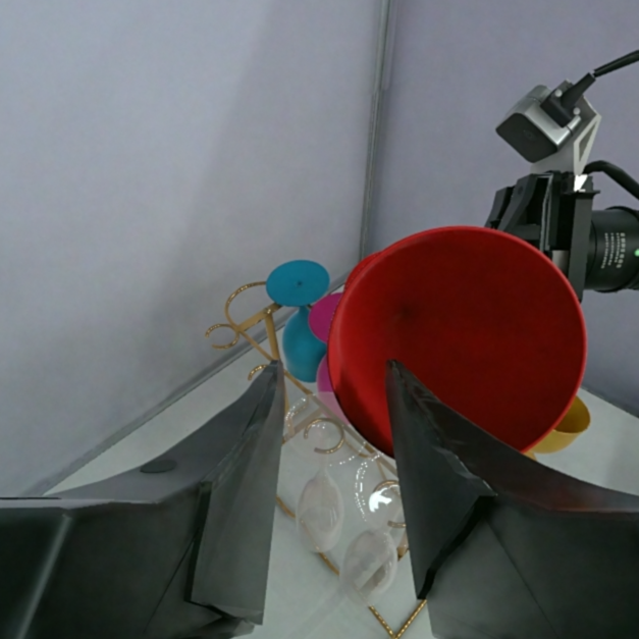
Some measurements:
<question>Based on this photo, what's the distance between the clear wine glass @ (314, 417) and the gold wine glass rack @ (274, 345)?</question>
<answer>0.153 m.</answer>
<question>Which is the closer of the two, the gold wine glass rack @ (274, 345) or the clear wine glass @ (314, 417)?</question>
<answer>The clear wine glass.</answer>
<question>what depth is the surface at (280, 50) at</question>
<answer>0.592 m.</answer>
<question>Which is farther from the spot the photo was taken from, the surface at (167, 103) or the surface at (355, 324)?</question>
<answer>The surface at (167, 103).</answer>
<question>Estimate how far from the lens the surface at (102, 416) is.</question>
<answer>0.686 m.</answer>
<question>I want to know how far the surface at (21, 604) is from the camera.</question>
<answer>0.027 m.</answer>
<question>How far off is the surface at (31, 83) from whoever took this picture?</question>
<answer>0.402 m.</answer>
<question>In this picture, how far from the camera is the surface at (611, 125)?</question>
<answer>0.571 m.</answer>
